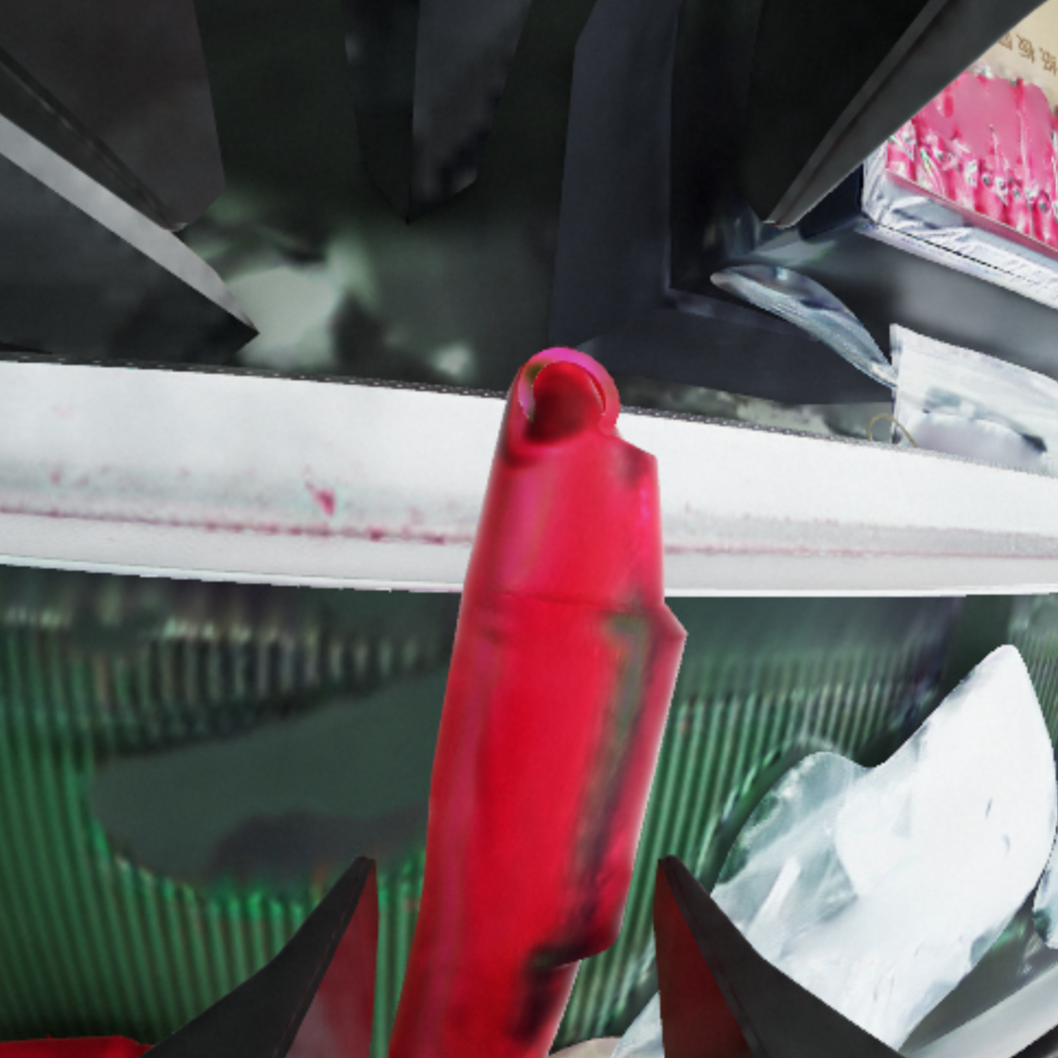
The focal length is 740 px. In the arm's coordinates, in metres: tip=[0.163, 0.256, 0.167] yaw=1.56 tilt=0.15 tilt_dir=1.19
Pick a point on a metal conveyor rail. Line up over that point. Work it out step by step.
Metal conveyor rail: pixel (42, 436)
Going straight down, the gripper lands at: (463, 677)
Error right in the picture ≈ -0.104 m
Error up in the picture ≈ 0.069 m
Picture right, in the arm's axes = (cos(yaw), sin(yaw)) = (cos(1.56), sin(1.56)) = (0.011, 1.000)
Picture up, in the arm's axes = (-sin(yaw), cos(yaw)) = (-1.000, 0.011)
Move = error right * picture right + error up * picture up = -0.104 * (0.011, 1.000) + 0.069 * (-1.000, 0.011) = (-0.070, -0.103) m
Target = tip + move = (0.163, 0.256) + (-0.070, -0.103) = (0.093, 0.153) m
Distance to move = sqrt((-0.070)^2 + (-0.103)^2) = 0.125 m
Lined up to begin with (within 0.02 m)? 0.125 >= 0.02, so no
